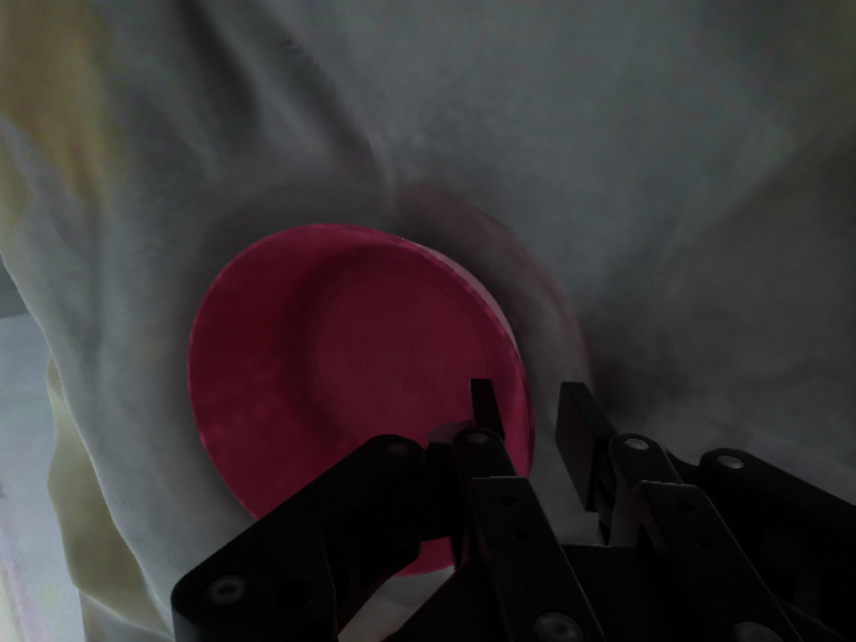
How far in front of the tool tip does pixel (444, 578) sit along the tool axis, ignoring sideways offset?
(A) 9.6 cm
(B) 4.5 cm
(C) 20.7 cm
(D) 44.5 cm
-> B
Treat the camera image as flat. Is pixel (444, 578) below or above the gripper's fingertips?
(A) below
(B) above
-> A
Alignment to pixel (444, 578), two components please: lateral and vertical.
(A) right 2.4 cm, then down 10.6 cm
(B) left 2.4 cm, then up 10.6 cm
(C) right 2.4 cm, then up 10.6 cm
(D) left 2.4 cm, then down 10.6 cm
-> D
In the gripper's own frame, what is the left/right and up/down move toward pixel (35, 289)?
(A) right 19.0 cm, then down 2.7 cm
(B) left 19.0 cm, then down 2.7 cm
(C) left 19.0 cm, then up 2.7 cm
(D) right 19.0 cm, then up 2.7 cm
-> C
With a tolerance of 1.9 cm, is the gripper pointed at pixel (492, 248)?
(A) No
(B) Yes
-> A
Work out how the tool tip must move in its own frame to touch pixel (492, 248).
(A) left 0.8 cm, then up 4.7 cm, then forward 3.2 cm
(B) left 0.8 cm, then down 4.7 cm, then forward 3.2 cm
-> A
